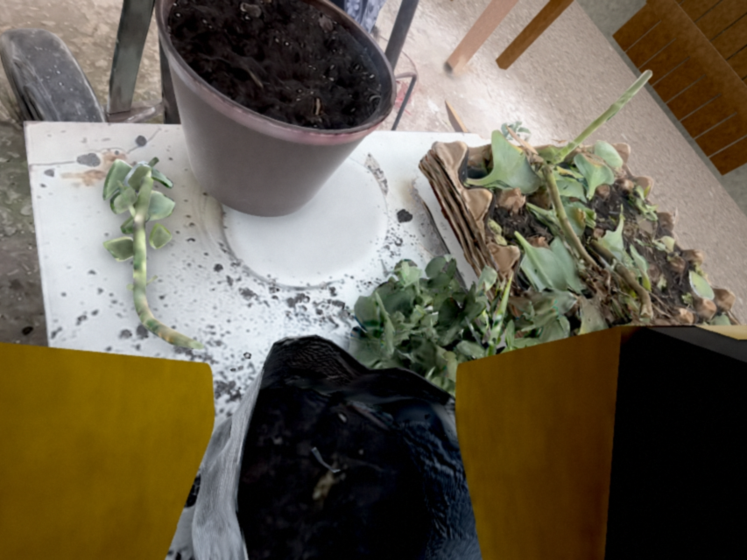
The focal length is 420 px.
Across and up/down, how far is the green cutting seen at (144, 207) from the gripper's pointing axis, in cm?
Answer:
14.4 centimetres left / 4.1 centimetres up
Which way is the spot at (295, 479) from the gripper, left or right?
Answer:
Left
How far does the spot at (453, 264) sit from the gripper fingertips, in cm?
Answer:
24.2 centimetres
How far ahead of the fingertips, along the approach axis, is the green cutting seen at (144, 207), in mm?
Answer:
201 millimetres
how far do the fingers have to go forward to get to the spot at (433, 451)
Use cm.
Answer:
11.0 centimetres
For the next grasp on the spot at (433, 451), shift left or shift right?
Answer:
Right
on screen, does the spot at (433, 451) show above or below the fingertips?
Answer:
Below
